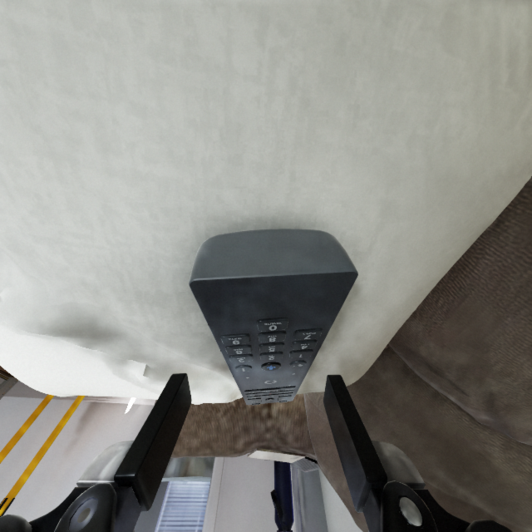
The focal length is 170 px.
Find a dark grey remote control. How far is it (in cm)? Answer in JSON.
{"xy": [276, 273], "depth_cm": 4.3}
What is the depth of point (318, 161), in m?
0.06
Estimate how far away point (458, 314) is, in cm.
17.5
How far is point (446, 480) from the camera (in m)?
0.28
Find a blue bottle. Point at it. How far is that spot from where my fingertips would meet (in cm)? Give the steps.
Where the fingertips would meet: at (257, 373), depth: about 10.1 cm
Blue bottle: at (280, 513), depth: about 77.8 cm
Ahead = object depth - fingertip depth = 77.8 - 10.1 = 67.7 cm
Right of the fingertips: about 6.9 cm
Down from the fingertips: about 103.8 cm
Straight-line distance = sqrt(ahead^2 + right^2 + down^2) = sqrt(67.7^2 + 6.9^2 + 103.8^2) = 124.1 cm
